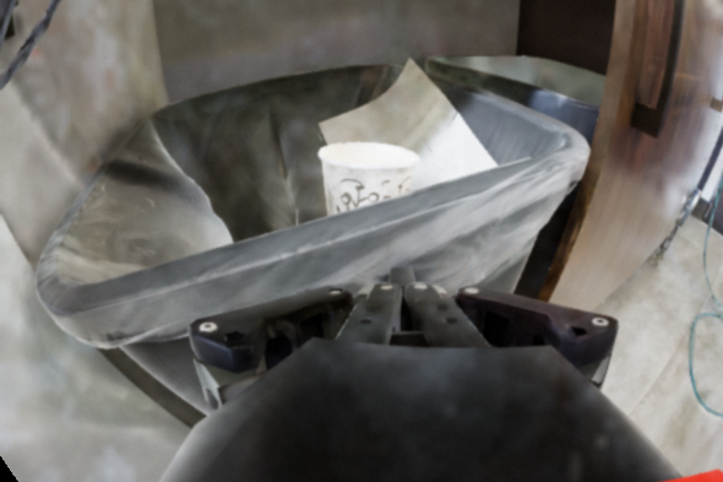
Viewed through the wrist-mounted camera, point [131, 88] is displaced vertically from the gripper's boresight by 188 mm up.
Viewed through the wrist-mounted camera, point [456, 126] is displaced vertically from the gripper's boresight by 110 mm up.
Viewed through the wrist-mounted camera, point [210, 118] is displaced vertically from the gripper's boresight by 147 mm up.
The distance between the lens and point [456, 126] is 332 mm.
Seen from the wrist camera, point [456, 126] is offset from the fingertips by 65 mm right.
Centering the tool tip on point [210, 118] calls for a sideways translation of 270 mm left.
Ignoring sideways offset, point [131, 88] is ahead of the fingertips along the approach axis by 175 mm.
